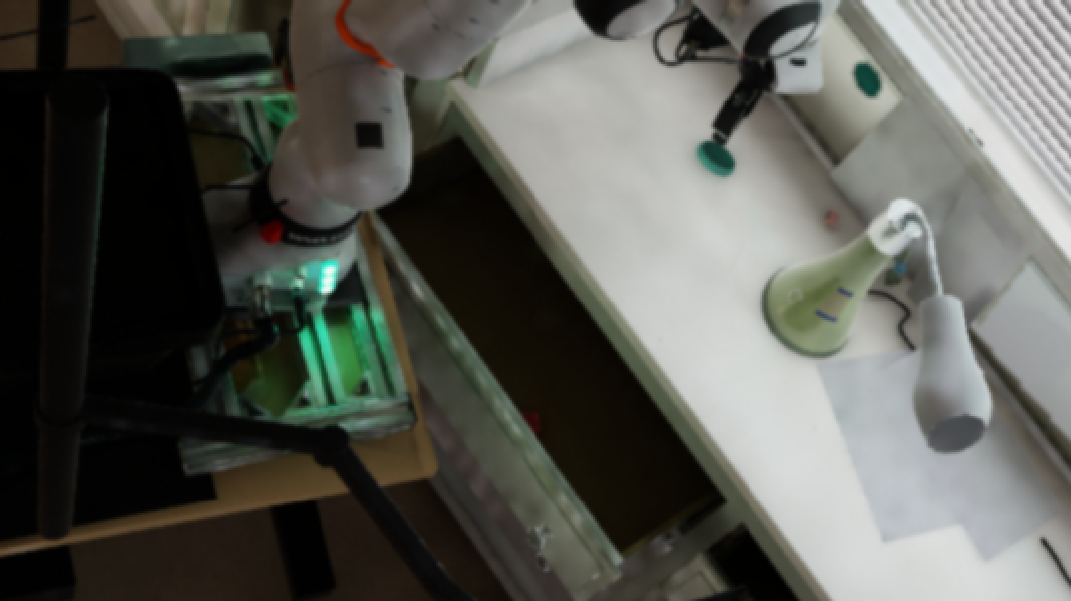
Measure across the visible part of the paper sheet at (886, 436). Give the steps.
Actual size ~ 26.1 cm
Endpoints: (867, 356), (910, 537)
Apparent size = sqrt((910 - 867)**2 + (537 - 356)**2) = 186 px
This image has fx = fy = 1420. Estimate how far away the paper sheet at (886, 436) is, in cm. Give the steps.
Distance = focal length * actual size / apparent size = 1420 * 26.1 / 186 = 199.3 cm
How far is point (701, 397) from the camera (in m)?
1.848
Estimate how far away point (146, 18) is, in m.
2.646
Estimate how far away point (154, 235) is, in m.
1.513
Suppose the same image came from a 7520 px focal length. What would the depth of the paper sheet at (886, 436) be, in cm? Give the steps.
Distance = focal length * actual size / apparent size = 7520 * 26.1 / 186 = 1055.2 cm
